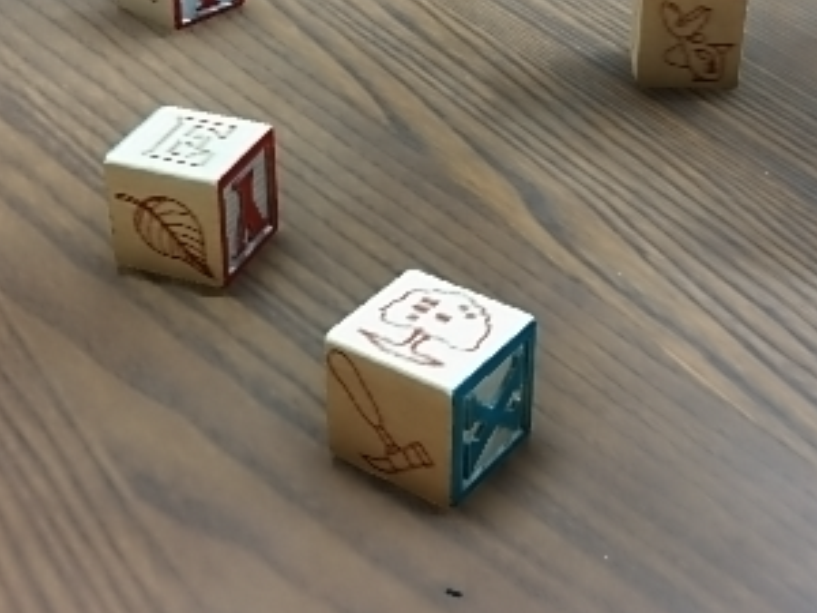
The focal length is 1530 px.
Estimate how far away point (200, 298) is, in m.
0.36
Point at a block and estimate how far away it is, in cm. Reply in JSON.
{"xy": [216, 197], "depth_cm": 34.7}
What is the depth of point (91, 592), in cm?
27.8
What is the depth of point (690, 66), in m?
0.45
